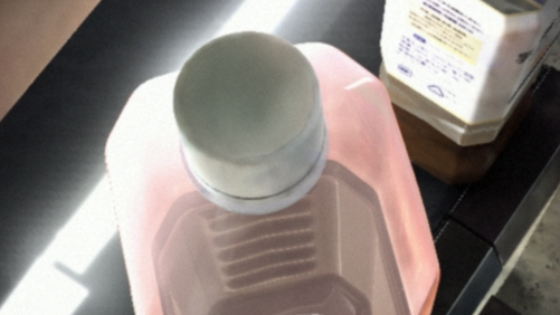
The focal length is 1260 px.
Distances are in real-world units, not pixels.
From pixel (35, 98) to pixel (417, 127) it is 18.1 cm.
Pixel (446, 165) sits 54.5 cm from the camera.
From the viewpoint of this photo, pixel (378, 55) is 59.2 cm away.
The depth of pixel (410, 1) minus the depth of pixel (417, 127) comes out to -9.5 cm.
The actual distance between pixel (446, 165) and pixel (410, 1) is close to 12.4 cm.
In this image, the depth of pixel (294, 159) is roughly 25.4 cm.
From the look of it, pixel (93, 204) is 56.9 cm from the camera.
